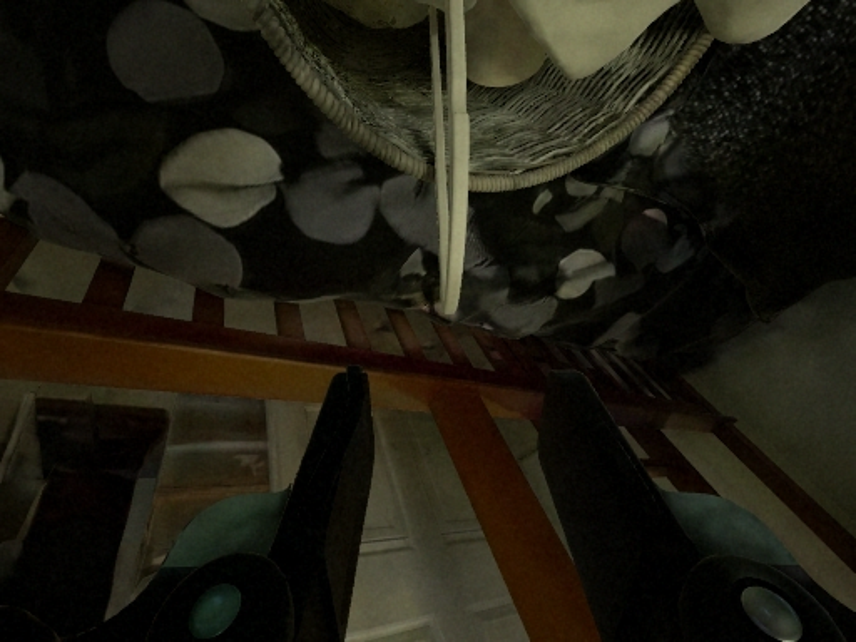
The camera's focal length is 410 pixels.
- The spot at pixel (554, 56): left or right of the hand? Reply in plain English.
- In this image, the spot at pixel (554, 56) sits on the gripper's right.
- Is the white hanger less than 60 mm from the gripper's fingertips? (yes/no)
- No
- Tell me how much farther the gripper must advance to line up with the spot at pixel (82, 348). I need it in millimeters. Reply in plain English.
- Counting only the direction the gripper points, the spot at pixel (82, 348) is ahead of the jaw tips by 250 mm.
- How far ahead of the fingertips, in the direction they point, is the spot at pixel (408, 99)? I need it in millimeters. Reply in plain English.
- In the pointing direction, the distance still to close between the jaws and the spot at pixel (408, 99) is 327 mm.
- Quick one: lateral offset from the jaws to the spot at pixel (82, 348)? I need it in millimeters. Reply in plain English.
- To line the gripper up with the spot at pixel (82, 348), it needs to move 314 mm left.
- how to center the jaws on the spot at pixel (408, 99)? left or right, up or down, how much
I need it in millimeters. Reply in plain English.
- To face the spot at pixel (408, 99) head-on, the hand should translate 22 mm left and 71 mm up.
- how far up or down should you move the gripper, in its own frame, to line up on the spot at pixel (554, 56)? I need it in millimeters. Reply in plain English.
- The TCP, moving up or down in the tool frame to center on the spot at pixel (554, 56), needs to go 84 mm up.
